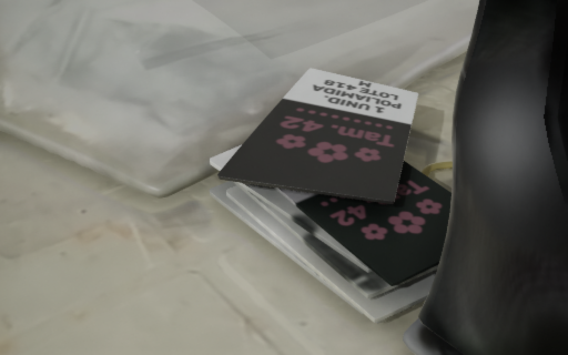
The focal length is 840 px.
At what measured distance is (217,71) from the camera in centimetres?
30.0

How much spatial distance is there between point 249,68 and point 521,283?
6.37 inches

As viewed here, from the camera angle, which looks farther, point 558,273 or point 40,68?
point 40,68

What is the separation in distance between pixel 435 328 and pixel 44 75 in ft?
0.566

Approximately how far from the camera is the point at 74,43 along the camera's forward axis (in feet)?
1.029

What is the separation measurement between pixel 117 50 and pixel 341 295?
0.139m

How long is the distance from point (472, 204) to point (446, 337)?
1.73 inches

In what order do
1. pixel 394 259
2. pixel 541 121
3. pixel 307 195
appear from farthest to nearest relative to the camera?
pixel 307 195, pixel 394 259, pixel 541 121

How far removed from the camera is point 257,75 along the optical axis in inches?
11.82

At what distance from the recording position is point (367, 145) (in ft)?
0.820

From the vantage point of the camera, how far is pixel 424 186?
0.242 metres

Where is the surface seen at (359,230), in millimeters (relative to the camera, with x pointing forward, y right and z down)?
(228, 21, 14)

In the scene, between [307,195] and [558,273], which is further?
[307,195]

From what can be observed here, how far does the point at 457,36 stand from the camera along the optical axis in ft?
1.073

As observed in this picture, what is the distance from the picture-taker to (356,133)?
0.837ft

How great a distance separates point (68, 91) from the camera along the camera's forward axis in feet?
0.959

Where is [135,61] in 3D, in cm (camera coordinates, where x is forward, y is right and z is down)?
(30.2, -5.3, -4.2)

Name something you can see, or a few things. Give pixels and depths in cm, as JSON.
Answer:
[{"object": "tag", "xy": [362, 117], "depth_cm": 26.2}]
